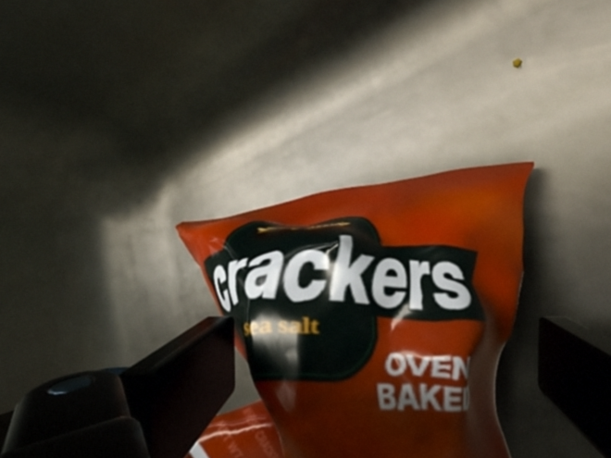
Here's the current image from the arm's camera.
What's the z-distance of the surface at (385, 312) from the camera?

87mm

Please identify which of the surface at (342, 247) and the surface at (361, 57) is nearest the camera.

The surface at (342, 247)

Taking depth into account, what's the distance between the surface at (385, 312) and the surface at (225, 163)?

133mm

